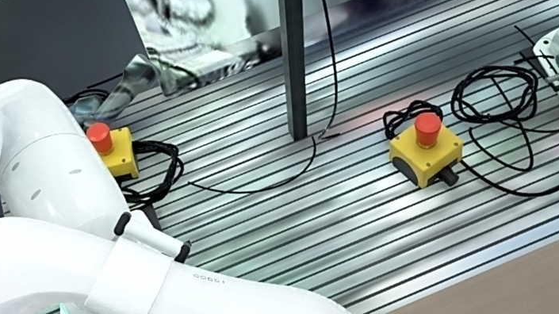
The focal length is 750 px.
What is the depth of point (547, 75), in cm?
119.0
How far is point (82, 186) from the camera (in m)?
0.74
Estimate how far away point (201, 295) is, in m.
0.42
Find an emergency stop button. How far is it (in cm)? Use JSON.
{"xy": [438, 147], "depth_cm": 108.7}
